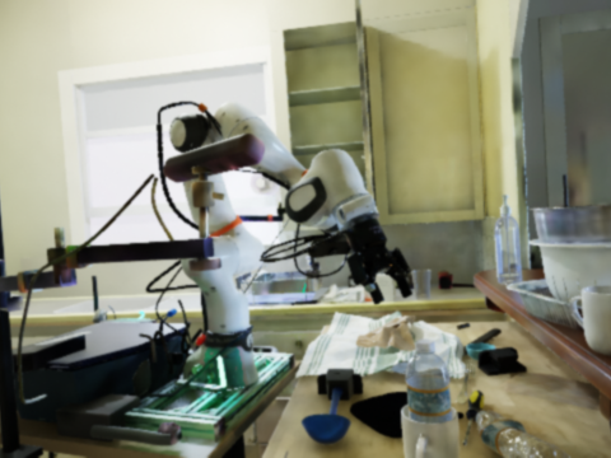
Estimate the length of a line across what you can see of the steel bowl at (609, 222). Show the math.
True size ≈ 7.2 cm
Opposite edges: (605, 205), (607, 244)
Size in the image = √((607 − 605)² + (244 − 205)²) = 39 px
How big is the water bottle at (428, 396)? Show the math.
True size ≈ 10.0 cm
Opposite edges: (425, 352), (430, 423)
Size in the image = √((430 − 425)² + (423 − 352)²) = 71 px
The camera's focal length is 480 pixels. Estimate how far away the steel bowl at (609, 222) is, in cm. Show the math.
Depth = focal length × true size / size in the image = 480 × 7.2 / 39 = 88.6 cm
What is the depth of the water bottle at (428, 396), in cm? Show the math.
Depth = focal length × true size / size in the image = 480 × 10.0 / 71 = 67.6 cm
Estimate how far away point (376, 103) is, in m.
2.251
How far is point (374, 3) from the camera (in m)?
2.236
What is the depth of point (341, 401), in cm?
102.3
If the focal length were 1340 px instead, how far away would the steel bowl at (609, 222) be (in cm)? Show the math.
Depth = focal length × true size / size in the image = 1340 × 7.2 / 39 = 247.4 cm
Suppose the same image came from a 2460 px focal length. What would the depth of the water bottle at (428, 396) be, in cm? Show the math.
Depth = focal length × true size / size in the image = 2460 × 10.0 / 71 = 346.5 cm
